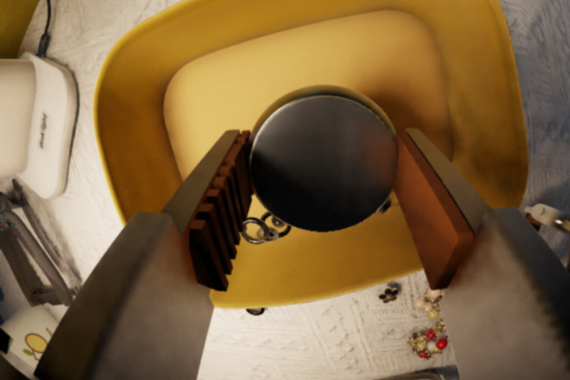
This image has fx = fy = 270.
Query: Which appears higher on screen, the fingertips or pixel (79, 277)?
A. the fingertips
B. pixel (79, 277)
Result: A. the fingertips
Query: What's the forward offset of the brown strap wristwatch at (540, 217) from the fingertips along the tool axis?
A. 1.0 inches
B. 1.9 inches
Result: A. 1.0 inches
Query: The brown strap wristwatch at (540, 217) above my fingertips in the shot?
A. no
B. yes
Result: A. no
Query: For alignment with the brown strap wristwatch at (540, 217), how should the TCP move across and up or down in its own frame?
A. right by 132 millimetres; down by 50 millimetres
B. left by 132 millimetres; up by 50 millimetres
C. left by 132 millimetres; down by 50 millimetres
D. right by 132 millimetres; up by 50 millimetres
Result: A. right by 132 millimetres; down by 50 millimetres
